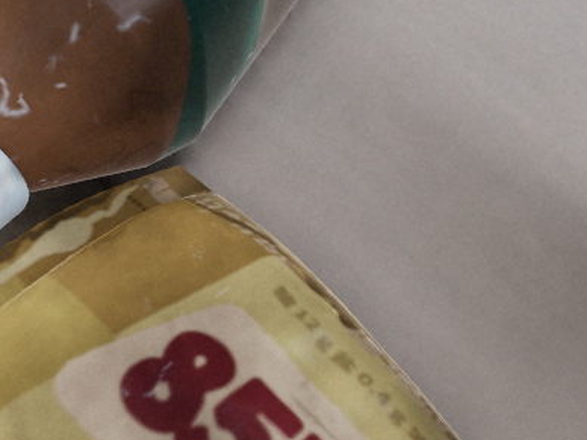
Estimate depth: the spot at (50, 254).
125 millimeters
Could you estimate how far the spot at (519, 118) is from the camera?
195 millimeters
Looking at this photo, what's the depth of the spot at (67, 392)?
97 millimeters
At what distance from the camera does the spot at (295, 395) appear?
99 millimeters
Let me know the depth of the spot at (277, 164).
172 millimeters
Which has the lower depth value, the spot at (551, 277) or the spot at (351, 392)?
the spot at (351, 392)
